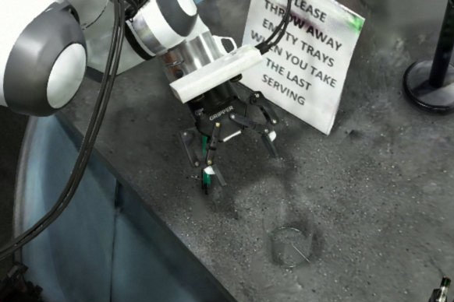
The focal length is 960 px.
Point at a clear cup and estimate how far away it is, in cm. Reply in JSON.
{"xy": [285, 247], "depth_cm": 146.8}
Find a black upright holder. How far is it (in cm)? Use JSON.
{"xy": [422, 87], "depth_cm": 171.1}
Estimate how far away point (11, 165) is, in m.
2.760
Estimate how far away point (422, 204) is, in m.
1.610
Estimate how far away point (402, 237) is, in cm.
157.6
